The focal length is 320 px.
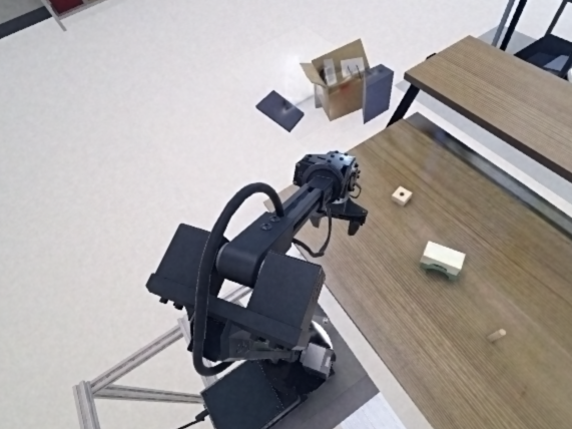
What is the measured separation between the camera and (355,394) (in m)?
0.485

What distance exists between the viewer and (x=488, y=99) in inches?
23.11

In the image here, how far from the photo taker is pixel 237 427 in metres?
0.433

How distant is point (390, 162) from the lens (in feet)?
2.344

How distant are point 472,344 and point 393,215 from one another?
266mm

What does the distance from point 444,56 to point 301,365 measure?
67.3 cm

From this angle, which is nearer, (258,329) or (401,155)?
(258,329)

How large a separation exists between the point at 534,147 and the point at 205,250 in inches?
23.09

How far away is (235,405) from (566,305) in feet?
1.796

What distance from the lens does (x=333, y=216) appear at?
52.4 cm

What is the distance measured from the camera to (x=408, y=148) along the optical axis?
0.728 metres

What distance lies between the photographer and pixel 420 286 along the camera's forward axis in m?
0.558

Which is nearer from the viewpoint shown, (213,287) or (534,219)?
(213,287)

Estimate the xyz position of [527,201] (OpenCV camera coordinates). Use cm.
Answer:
(47.6, -2.4, 61.3)

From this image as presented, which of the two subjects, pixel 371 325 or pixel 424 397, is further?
pixel 371 325

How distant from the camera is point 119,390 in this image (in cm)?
66.3

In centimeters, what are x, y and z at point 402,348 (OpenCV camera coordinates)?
(19.1, 22.0, 50.9)
